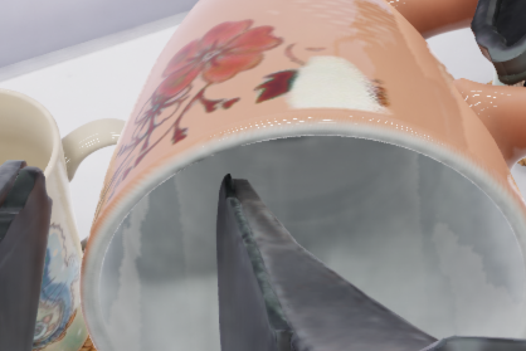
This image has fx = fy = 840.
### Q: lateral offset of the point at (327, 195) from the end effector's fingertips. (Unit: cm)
right 4.9

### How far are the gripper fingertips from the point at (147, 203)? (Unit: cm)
4.4

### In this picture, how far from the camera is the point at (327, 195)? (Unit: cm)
22.3

